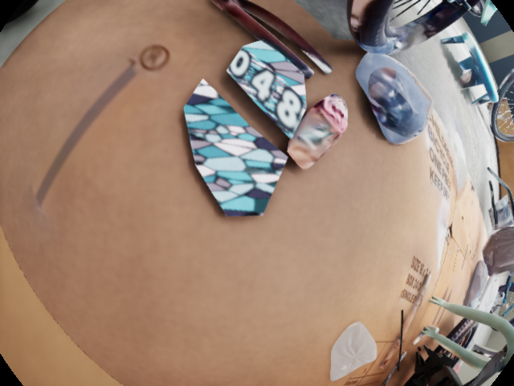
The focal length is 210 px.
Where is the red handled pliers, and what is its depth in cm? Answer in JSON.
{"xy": [243, 20], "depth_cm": 20.5}
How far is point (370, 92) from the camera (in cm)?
25.3
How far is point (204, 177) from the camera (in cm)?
18.8
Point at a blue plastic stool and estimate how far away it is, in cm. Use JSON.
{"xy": [463, 83], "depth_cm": 46.4}
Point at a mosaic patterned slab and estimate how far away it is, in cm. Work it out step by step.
Pixel: (238, 159)
Opposite edges: (185, 120), (270, 198)
Apparent size = sqrt((270 - 185)**2 + (198 - 120)**2) = 115 px
Real size ~ 11.3 cm
Depth = focal length * real size / apparent size = 210 * 11.3 / 115 = 20.6 cm
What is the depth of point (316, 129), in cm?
20.2
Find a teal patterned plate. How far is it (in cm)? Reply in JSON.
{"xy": [272, 78], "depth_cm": 20.5}
